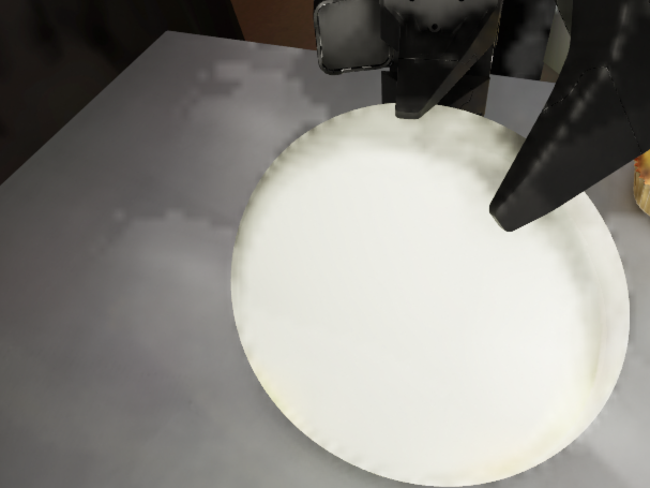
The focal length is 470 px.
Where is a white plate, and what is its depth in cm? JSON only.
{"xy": [346, 307], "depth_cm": 22.3}
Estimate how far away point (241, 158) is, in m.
0.44
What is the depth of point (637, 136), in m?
0.15
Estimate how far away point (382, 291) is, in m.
0.21
